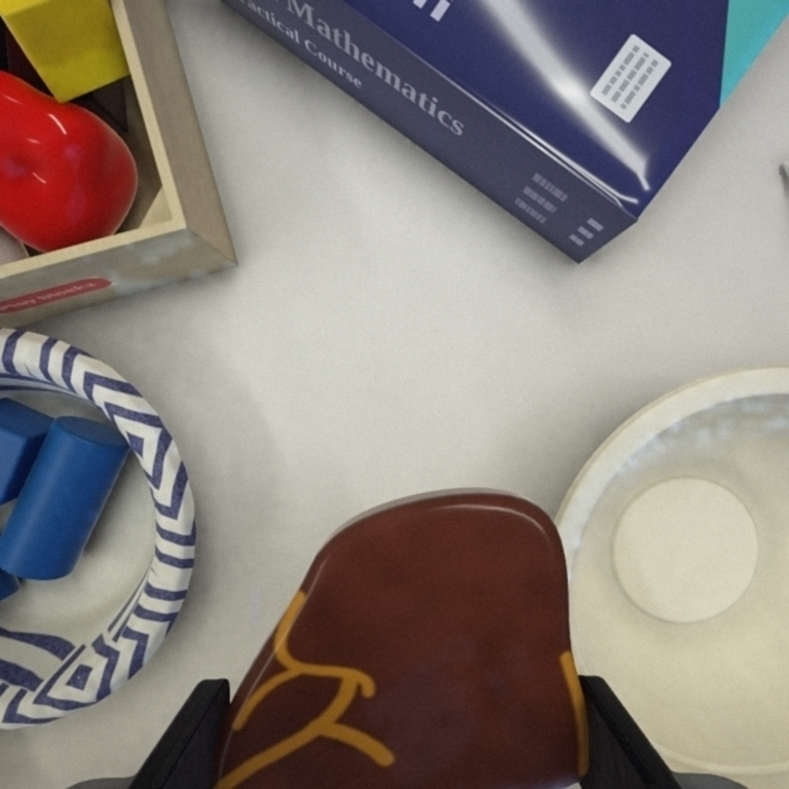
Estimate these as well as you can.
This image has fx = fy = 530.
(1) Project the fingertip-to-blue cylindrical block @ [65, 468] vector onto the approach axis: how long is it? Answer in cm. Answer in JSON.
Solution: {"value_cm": 7.2}
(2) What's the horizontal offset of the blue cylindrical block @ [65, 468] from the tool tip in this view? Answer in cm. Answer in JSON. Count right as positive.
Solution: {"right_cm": -12.4}
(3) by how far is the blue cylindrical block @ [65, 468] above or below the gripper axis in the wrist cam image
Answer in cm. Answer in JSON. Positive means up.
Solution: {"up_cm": 4.4}
